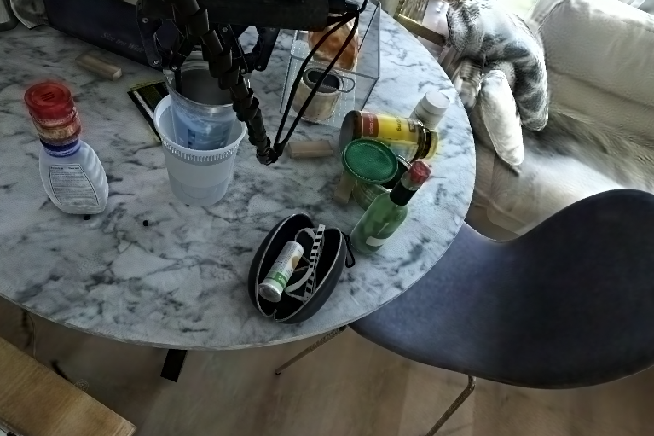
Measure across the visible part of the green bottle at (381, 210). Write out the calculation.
Actual size: about 4.8 cm
Edges: (372, 202), (399, 225)
Apparent size = sqrt((399 - 372)^2 + (225 - 202)^2) = 35 px
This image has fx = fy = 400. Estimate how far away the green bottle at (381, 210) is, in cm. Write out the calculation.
Distance = focal length * actual size / apparent size = 400 * 4.8 / 35 = 54.9 cm
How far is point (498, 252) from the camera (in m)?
1.026
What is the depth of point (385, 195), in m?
0.529
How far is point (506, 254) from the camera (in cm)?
101.2
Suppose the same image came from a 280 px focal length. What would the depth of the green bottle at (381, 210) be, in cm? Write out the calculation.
Distance = focal length * actual size / apparent size = 280 * 4.8 / 35 = 38.4 cm
